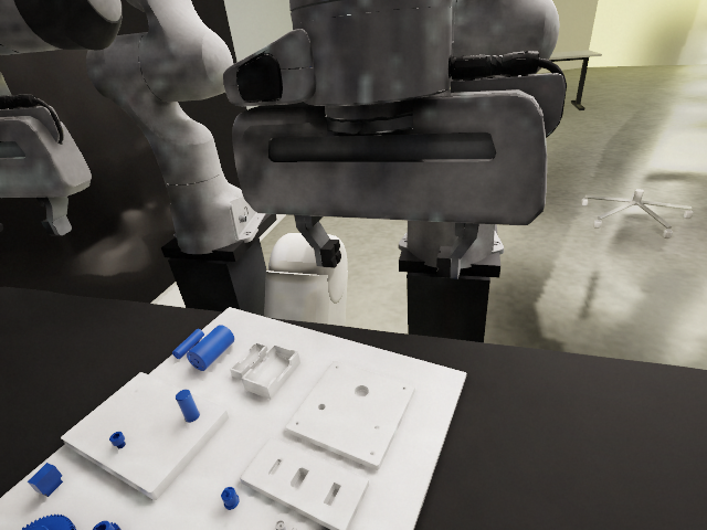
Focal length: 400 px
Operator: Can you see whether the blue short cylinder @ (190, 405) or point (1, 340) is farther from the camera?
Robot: point (1, 340)
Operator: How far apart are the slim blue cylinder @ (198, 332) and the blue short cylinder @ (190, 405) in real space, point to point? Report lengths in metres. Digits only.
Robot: 0.162
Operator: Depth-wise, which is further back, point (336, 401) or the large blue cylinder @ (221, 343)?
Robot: large blue cylinder @ (221, 343)
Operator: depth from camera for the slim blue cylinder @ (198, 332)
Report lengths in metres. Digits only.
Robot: 0.577
